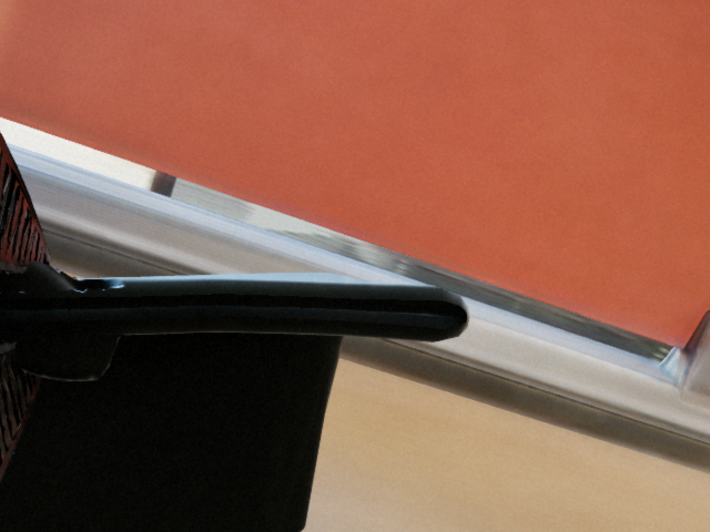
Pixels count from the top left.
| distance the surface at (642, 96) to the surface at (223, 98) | 0.323m. |
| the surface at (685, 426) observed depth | 0.763m. |
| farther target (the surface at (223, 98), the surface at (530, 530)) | The surface at (223, 98). |
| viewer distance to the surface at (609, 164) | 0.746m. |
